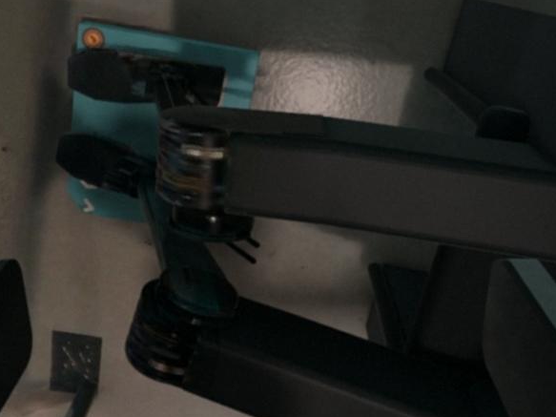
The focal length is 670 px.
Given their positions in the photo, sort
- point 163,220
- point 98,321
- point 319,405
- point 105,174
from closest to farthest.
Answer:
point 319,405 < point 163,220 < point 105,174 < point 98,321

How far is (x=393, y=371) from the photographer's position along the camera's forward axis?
0.782m

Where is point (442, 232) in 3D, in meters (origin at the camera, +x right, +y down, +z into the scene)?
(0.160, 0.023, 0.653)

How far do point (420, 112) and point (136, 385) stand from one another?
792mm

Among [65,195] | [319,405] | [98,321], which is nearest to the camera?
[319,405]

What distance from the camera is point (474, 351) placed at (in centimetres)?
83.4

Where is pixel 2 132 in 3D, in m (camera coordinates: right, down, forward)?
(-0.494, -0.137, 1.212)

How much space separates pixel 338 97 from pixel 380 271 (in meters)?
0.332

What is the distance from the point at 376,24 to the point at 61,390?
96.2cm

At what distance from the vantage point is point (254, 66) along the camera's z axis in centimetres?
112.3

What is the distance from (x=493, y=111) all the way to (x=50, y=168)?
32.19 inches

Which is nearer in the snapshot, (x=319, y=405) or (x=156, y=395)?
(x=319, y=405)

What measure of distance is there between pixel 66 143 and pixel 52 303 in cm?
36.0

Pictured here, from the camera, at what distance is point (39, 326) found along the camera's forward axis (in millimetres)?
1351

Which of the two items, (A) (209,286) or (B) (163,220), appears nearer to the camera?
(A) (209,286)

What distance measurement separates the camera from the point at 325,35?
1142 mm

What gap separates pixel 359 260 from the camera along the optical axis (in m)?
1.287

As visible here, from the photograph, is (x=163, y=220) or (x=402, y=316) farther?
(x=402, y=316)

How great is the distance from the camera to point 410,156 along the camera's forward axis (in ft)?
2.084

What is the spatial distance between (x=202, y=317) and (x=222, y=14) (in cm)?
60.0

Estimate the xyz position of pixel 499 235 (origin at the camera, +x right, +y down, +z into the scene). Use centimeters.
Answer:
(21.3, 2.6, 64.7)

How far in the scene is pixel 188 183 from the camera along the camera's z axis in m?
0.668

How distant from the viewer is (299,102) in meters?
1.183
